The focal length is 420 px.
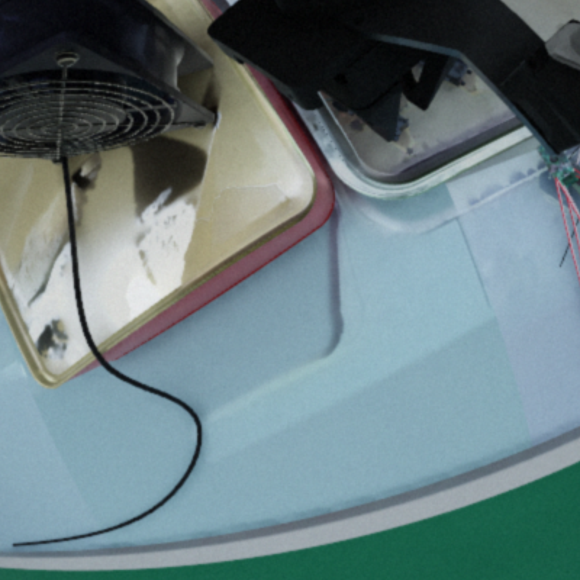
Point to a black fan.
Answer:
(44,51)

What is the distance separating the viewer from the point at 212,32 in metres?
0.143

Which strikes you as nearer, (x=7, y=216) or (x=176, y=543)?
(x=7, y=216)

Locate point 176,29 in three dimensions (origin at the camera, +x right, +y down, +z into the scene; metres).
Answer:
(-0.054, -0.121, 0.167)

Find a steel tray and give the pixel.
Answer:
(453, 157)

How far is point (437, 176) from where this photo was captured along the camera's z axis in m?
0.232

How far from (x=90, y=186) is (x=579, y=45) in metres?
0.256

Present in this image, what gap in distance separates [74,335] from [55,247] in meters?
0.060

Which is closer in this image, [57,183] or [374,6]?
[374,6]

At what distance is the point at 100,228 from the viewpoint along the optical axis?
0.241 metres

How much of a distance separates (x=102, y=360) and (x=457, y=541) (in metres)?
0.289

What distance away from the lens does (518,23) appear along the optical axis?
9.3cm

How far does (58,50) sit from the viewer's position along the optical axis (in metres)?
0.108

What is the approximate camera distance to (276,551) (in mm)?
293

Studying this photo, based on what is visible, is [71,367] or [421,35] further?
[71,367]

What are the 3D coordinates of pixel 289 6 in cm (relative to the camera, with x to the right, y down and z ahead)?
(-0.2, -9.6, 12.2)

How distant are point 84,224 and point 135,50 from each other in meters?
0.133

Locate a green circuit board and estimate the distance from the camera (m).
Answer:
(557,164), 0.217 m

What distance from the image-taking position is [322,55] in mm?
118

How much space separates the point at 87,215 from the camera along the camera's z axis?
0.243 meters
